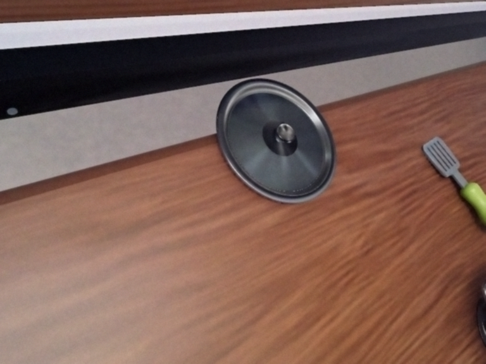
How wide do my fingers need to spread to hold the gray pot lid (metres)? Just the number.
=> 0.097
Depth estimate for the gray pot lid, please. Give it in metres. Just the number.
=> 0.240
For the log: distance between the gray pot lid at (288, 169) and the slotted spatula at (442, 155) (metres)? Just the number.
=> 0.179
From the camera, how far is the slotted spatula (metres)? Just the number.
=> 0.325
